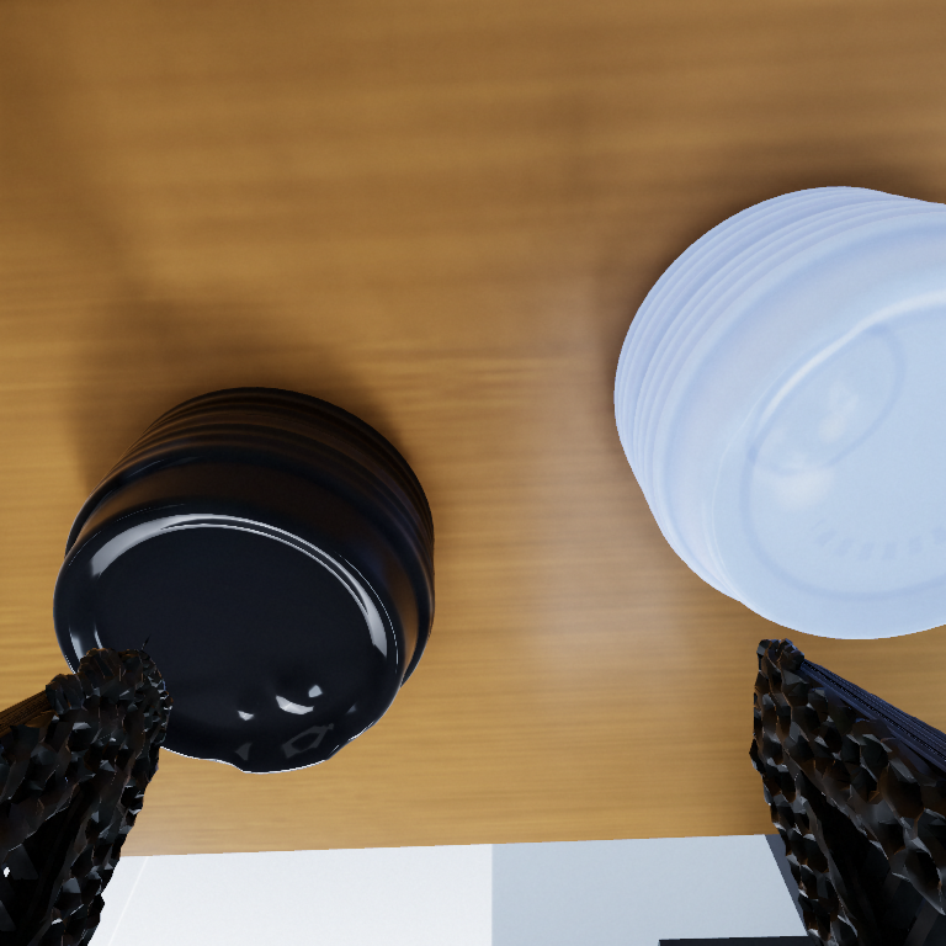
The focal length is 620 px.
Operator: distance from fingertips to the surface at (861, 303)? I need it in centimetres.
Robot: The gap is 8.3 centimeters.
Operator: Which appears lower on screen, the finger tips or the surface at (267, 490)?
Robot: In the picture, the finger tips appear lower than the surface at (267, 490).
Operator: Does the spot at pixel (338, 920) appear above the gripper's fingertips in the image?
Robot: No.
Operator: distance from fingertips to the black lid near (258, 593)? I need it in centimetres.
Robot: The gap is 5.0 centimeters.
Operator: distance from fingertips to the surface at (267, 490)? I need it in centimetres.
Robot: The gap is 5.0 centimeters.
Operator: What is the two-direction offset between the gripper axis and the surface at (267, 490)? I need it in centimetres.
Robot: Shift 3.6 centimeters to the left and 1.7 centimeters up.
